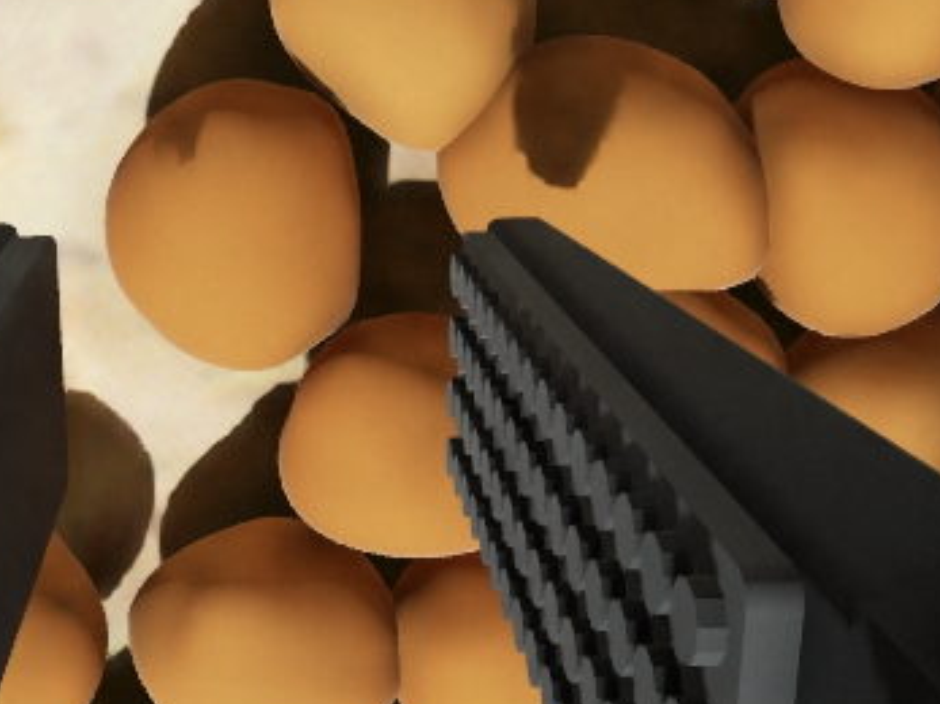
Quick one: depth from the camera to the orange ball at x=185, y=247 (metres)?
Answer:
0.134 m
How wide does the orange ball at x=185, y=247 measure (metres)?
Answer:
0.026 m
